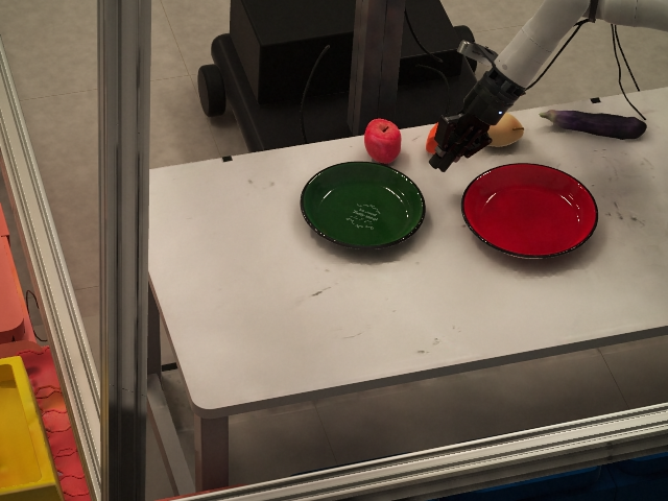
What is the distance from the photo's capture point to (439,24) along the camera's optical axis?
5.34 meters

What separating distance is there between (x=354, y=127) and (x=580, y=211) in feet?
2.77

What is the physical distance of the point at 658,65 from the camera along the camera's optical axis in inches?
220.67

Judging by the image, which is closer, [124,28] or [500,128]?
[124,28]

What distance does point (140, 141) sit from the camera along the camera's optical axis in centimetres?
332.3

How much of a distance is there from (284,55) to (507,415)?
36.35 inches

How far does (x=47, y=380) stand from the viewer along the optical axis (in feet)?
14.32

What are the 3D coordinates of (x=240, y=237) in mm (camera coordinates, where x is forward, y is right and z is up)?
(4361, -166, 23)

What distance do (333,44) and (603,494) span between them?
1.31m

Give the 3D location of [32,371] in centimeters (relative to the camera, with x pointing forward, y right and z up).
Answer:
(437.9, -53.8, -21.5)

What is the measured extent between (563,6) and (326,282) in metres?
0.63

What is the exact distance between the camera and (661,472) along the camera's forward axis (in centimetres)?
433.7

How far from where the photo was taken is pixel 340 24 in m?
5.18

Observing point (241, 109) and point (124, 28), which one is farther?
point (241, 109)

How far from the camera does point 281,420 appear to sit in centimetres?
477.7

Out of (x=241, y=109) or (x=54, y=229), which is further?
(x=241, y=109)

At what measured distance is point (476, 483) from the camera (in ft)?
13.42
